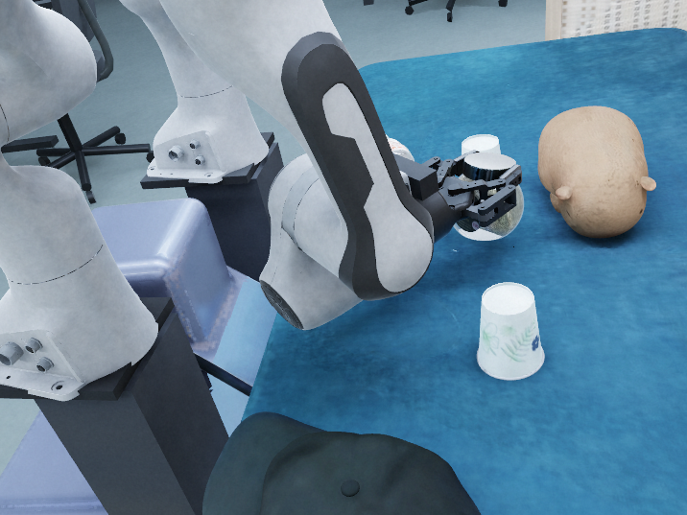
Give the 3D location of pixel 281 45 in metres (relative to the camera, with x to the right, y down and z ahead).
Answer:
(-0.043, -0.148, 0.478)

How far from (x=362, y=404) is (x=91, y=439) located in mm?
385

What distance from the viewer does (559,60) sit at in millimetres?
1383

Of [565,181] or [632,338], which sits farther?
[565,181]

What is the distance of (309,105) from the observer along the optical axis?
49.0 centimetres

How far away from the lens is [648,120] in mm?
1110

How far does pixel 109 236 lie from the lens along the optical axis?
3.417ft

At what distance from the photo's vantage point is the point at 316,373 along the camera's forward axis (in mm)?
759

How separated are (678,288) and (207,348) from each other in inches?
26.50

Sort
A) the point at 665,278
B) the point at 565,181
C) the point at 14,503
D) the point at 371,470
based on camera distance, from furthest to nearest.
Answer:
the point at 14,503 > the point at 565,181 > the point at 665,278 > the point at 371,470

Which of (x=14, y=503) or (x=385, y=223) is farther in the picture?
(x=14, y=503)

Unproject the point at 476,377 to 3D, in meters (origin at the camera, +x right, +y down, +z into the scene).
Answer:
(0.141, 0.128, 0.710)

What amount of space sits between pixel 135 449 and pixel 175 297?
0.735ft

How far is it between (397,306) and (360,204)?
305 millimetres

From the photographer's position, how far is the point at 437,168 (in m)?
0.862

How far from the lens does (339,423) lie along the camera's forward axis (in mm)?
692

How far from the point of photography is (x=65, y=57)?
0.676 m
